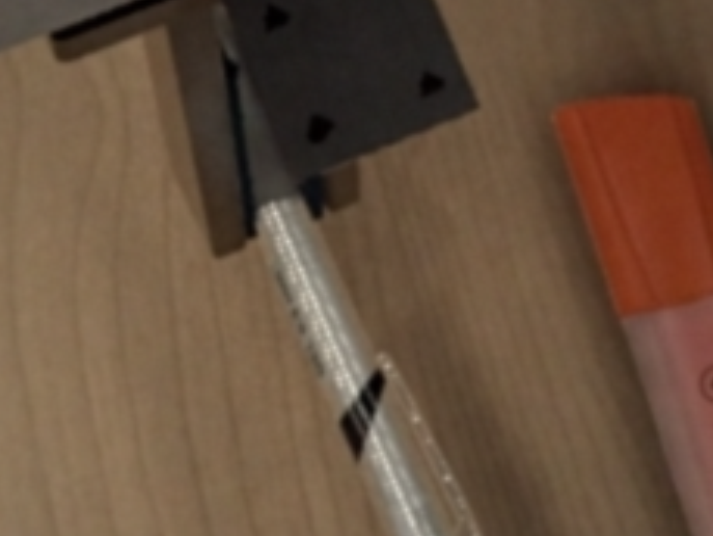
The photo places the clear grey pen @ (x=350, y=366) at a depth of 578mm.
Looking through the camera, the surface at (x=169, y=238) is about 649mm away.
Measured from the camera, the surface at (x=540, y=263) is 647mm away.
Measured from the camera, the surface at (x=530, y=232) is 648mm away.
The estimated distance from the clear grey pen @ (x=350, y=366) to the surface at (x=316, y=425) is 64mm.
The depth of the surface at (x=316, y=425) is 641mm.
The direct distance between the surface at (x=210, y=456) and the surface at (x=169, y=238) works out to 41mm.
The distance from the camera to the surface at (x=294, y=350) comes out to 644mm.
